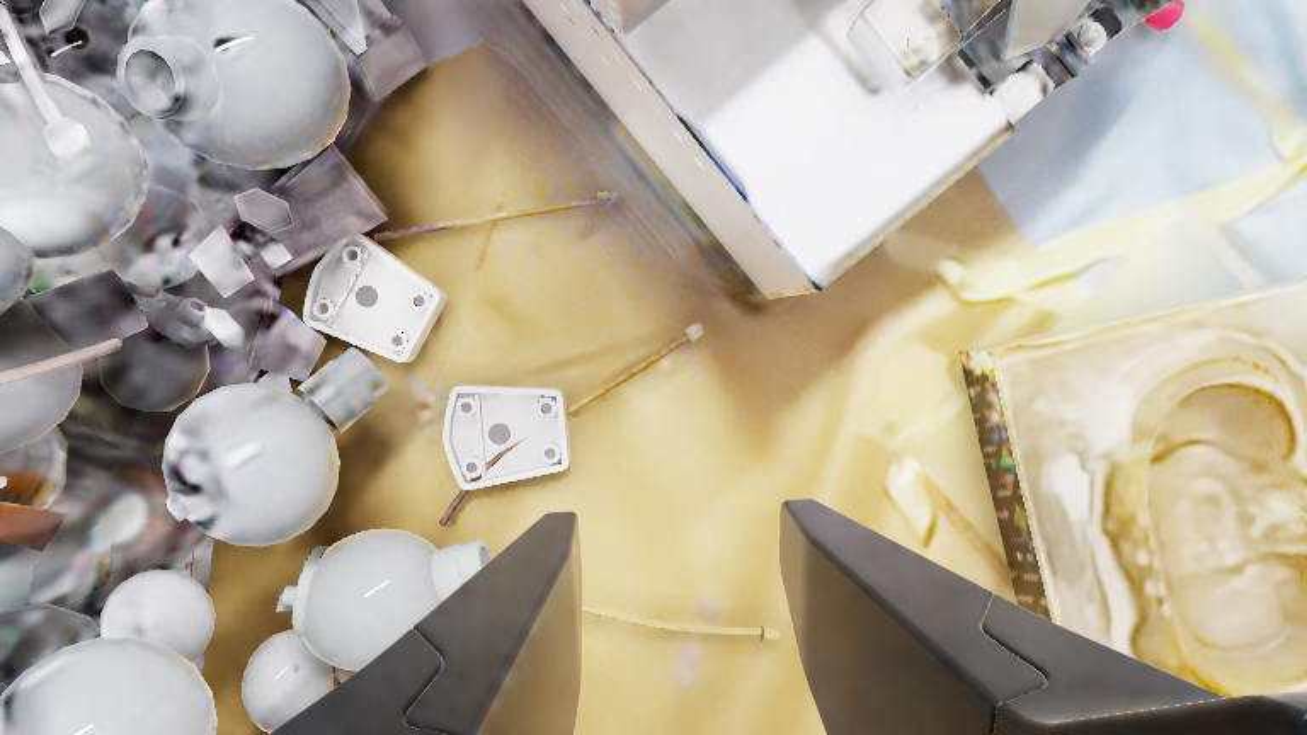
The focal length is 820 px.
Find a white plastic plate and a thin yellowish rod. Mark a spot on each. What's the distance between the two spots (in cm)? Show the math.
White plastic plate: at (353, 273), depth ≈ 21.9 cm
Thin yellowish rod: at (764, 633), depth ≈ 22.2 cm
Difference across the image ≈ 14.6 cm
Depth difference = 22.2 − 21.9 = 0.3 cm
Distance = √(difference across the image² + depth difference²) = √(14.6² + 0.3²) = 14.6 cm
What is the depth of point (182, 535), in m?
0.21
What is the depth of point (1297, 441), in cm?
19.9
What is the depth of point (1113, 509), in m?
0.20
